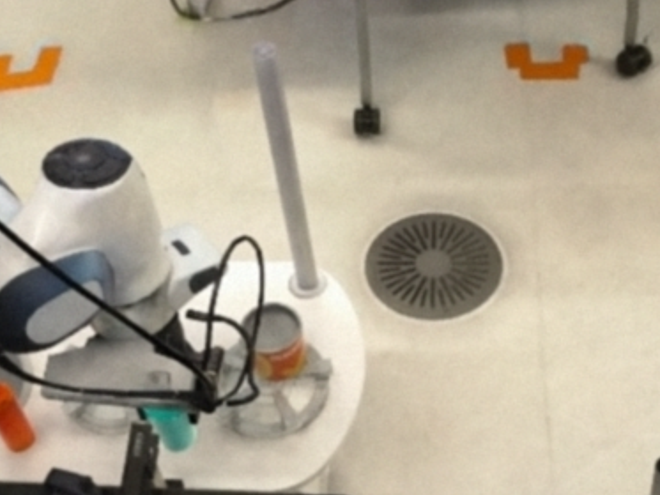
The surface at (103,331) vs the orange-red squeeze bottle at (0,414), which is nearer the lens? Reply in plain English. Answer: Comparing how far the surface at (103,331) and the orange-red squeeze bottle at (0,414) are from the camera, the nearer is the surface at (103,331).
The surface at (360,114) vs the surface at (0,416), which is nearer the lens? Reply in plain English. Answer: Comparing how far the surface at (360,114) and the surface at (0,416) are from the camera, the nearer is the surface at (0,416).
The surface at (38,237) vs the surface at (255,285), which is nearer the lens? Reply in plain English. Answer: Comparing how far the surface at (38,237) and the surface at (255,285) are from the camera, the nearer is the surface at (38,237).
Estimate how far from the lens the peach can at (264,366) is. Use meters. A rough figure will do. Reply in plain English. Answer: The distance from the camera to the peach can at (264,366) is 1.17 m.
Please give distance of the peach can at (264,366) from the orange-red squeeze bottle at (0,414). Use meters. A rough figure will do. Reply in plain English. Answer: From the peach can at (264,366) to the orange-red squeeze bottle at (0,414) it is 0.28 m.
